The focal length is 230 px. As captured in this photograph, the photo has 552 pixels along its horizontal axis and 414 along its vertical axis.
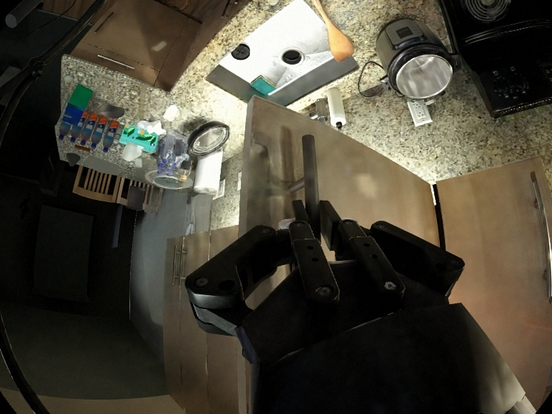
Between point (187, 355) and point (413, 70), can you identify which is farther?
point (187, 355)

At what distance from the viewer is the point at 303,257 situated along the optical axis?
90 mm

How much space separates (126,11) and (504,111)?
5.736ft

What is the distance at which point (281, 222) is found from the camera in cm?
14.0

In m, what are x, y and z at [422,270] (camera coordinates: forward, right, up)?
(0.093, 0.072, -0.031)

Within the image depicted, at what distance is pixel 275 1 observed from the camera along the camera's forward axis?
496 mm

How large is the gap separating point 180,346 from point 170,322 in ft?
0.53

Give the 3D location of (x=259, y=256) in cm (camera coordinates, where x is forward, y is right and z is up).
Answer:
(12.4, -0.9, -2.7)

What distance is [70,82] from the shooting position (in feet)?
2.13

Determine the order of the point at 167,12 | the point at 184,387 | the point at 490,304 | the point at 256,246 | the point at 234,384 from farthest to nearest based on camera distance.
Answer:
the point at 167,12
the point at 184,387
the point at 234,384
the point at 490,304
the point at 256,246

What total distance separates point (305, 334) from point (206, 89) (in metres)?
1.04

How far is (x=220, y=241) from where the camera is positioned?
0.84 metres

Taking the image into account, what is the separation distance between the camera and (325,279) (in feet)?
0.26

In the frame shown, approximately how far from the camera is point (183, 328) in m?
0.92

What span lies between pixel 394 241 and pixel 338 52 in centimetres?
82.0

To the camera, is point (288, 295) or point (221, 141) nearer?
point (288, 295)

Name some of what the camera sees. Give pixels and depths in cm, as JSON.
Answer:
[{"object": "cooking pot", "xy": [428, 80], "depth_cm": 58.6}, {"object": "cabinet door", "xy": [149, 33], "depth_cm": 85.0}, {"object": "tissue box", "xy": [132, 152], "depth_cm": 109.1}]

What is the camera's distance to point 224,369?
670 mm
